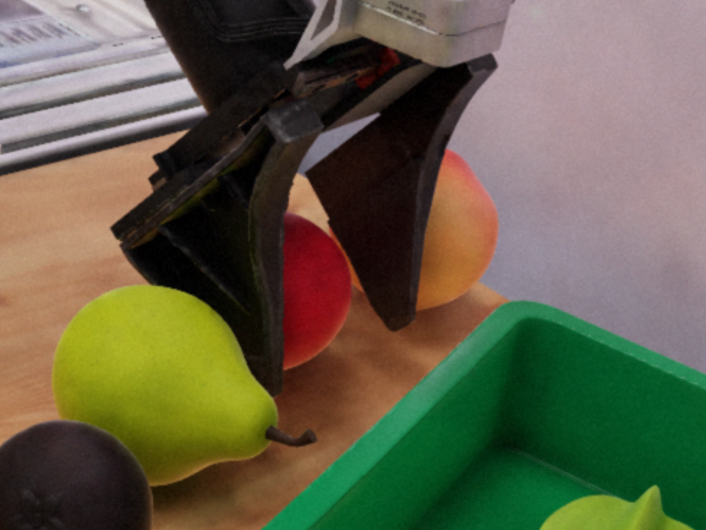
Is distance camera to the spot at pixel (670, 416) smaller than 900 millimeters?
Yes.

If I'm looking through this camera, how far away is the dark round fruit at pixel (71, 475)?
~511 millimeters.

How far does the green pear at pixel (165, 355) lie from the point of view of this shot?
~568 millimeters.

